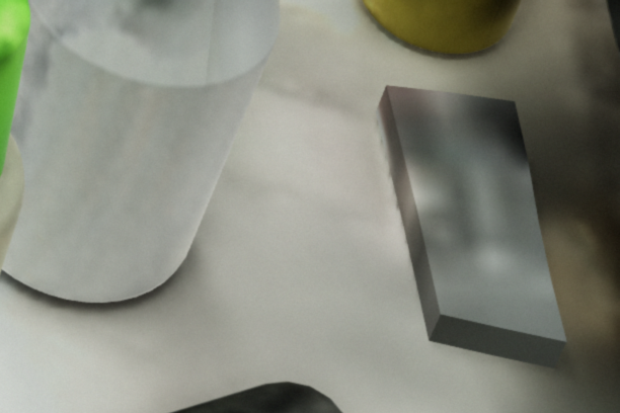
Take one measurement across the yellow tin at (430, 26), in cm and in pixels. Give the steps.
Real span ≈ 2.3 cm
Opposite edges: (382, 26), (510, 28)
Span in the image = sqrt((510 - 382)^2 + (28 - 26)^2) = 128 px
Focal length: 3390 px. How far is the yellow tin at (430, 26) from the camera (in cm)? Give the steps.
Distance from the camera = focal length * real span / span in the image = 3390 * 2.3 / 128 = 60.9 cm
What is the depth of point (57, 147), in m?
0.508
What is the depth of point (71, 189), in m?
0.513
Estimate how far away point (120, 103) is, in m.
0.497
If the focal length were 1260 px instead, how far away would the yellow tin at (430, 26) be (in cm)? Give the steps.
Distance from the camera = focal length * real span / span in the image = 1260 * 2.3 / 128 = 22.6 cm
